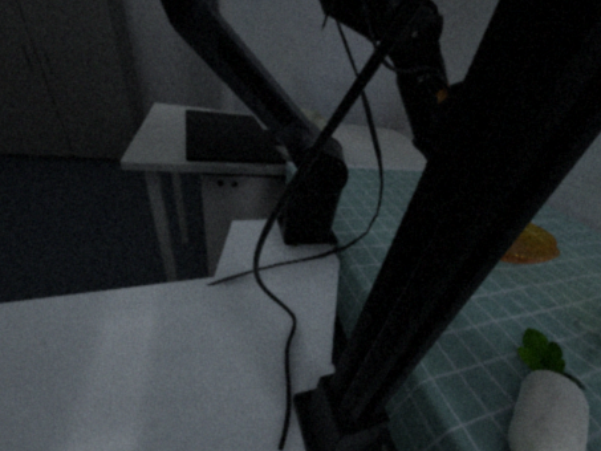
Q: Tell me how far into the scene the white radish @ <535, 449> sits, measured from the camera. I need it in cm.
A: Approx. 20.2 cm
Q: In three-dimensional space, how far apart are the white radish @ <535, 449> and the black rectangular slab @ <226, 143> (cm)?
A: Approx. 90.8 cm
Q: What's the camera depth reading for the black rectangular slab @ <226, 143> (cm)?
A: Approx. 86.8 cm
